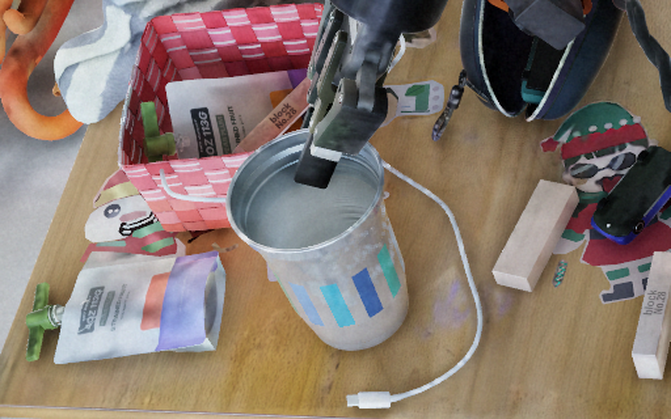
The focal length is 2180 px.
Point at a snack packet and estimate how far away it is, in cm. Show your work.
Position in the image: (105, 310)
Edges: (48, 319), (224, 299)
Size in the image = √((224 - 48)² + (319 - 299)²) = 177 px
True size ≈ 11.8 cm
Distance from the camera = focal length · true size / size in the image = 2180 · 11.8 / 177 = 145.3 cm
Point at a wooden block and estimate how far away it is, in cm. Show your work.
Position in the image: (537, 220)
Edges: (516, 224), (555, 245)
Size in the image = √((555 - 516)² + (245 - 224)²) = 44 px
True size ≈ 2.7 cm
Distance from the camera = focal length · true size / size in the image = 2180 · 2.7 / 44 = 133.8 cm
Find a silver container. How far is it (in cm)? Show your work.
Position in the image: (344, 249)
Edges: (292, 131), (339, 349)
Size in the image = √((339 - 292)² + (349 - 131)²) = 223 px
True size ≈ 14.1 cm
Distance from the camera = focal length · true size / size in the image = 2180 · 14.1 / 223 = 137.8 cm
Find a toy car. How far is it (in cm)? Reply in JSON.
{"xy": [625, 210], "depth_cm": 134.8}
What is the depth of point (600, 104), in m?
1.428
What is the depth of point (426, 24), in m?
1.238
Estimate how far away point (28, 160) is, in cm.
231.7
